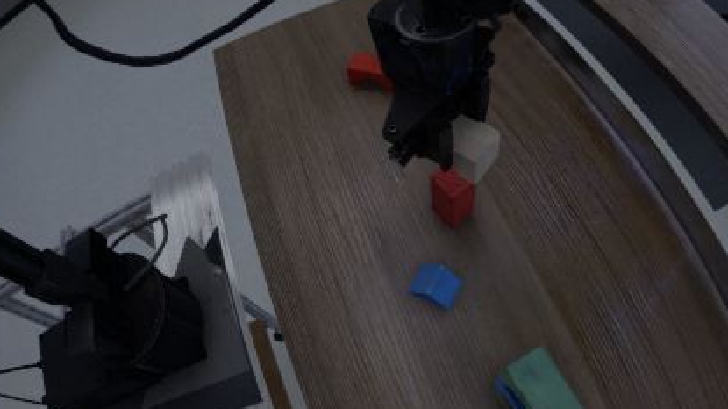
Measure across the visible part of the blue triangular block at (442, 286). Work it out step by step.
Actual span ≈ 4.1 cm
Edge pixels: (416, 273), (457, 294)
Span in pixels = √((457 − 416)² + (294 − 273)²) = 46 px
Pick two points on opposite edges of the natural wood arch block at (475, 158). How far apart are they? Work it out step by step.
Actual span ≈ 4.1 cm
Edge pixels: (475, 121), (475, 184)
Span in pixels = 184 − 121 = 63 px
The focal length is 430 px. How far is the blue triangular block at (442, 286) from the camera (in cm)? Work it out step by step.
Depth = focal length × actual span / span in pixels = 430 × 4.1 / 46 = 38.3 cm
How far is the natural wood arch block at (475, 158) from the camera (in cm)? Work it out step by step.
Depth = focal length × actual span / span in pixels = 430 × 4.1 / 63 = 28.0 cm
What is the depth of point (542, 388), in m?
0.251
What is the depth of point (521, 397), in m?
0.252
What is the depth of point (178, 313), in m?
0.328
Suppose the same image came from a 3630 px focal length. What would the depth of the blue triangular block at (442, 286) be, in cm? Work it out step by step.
Depth = focal length × actual span / span in pixels = 3630 × 4.1 / 46 = 323.5 cm
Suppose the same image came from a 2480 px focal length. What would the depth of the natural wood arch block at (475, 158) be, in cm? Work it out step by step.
Depth = focal length × actual span / span in pixels = 2480 × 4.1 / 63 = 161.4 cm
